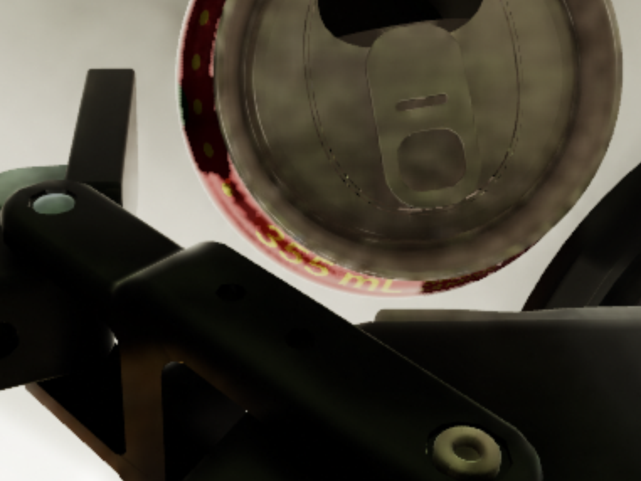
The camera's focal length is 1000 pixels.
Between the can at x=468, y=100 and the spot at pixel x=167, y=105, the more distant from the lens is the spot at pixel x=167, y=105.
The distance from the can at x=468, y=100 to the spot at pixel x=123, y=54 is 5 inches.
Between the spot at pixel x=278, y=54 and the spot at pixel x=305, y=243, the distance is 1 inch.
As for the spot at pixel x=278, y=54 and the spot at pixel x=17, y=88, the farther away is the spot at pixel x=17, y=88.
